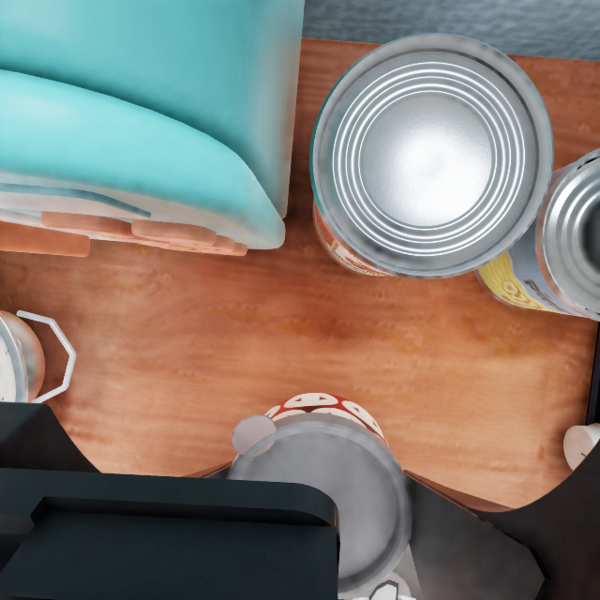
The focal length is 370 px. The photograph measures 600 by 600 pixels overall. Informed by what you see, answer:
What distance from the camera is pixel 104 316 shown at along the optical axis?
0.199 meters

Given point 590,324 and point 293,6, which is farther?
point 590,324

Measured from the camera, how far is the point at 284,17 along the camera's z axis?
0.326ft

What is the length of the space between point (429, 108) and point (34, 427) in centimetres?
11.7

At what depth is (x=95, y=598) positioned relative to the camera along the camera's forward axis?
0.030 m

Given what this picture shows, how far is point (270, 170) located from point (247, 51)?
0.033 metres

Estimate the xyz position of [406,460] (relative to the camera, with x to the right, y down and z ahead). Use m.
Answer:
(0.056, 0.085, 0.197)

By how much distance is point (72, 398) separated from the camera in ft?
0.667

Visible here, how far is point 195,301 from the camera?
197 mm

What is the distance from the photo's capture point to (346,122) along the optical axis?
107 mm

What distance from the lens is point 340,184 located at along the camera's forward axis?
4.27 inches

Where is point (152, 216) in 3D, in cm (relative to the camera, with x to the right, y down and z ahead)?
(-3.3, -1.9, 8.4)

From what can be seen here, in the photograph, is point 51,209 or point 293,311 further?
point 293,311

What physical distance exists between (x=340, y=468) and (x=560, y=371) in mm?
135

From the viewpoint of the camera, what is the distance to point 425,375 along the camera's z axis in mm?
194

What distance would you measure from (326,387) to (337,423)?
0.070 metres

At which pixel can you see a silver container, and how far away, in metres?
(28, 353), 0.195 metres

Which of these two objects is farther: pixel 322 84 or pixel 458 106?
pixel 322 84
